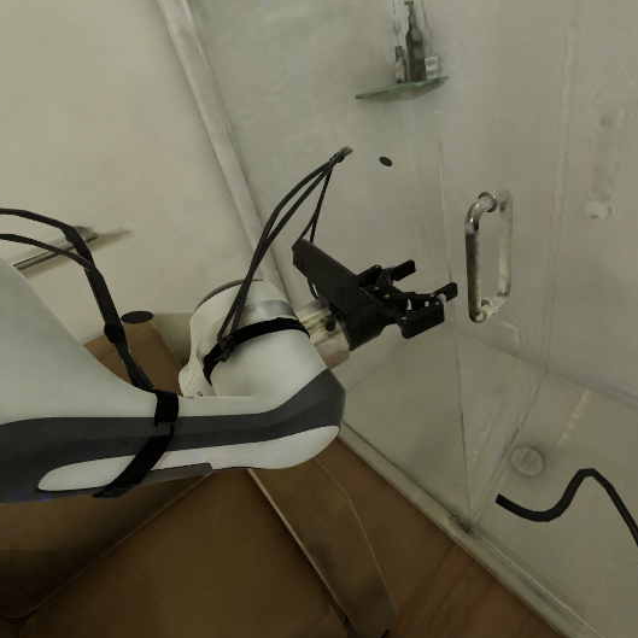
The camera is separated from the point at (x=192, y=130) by 1.044 meters.
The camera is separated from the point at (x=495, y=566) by 1.150 meters.
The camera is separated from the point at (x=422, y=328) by 0.457 meters.
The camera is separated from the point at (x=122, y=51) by 0.895 meters.
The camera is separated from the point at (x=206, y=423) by 0.252 meters.
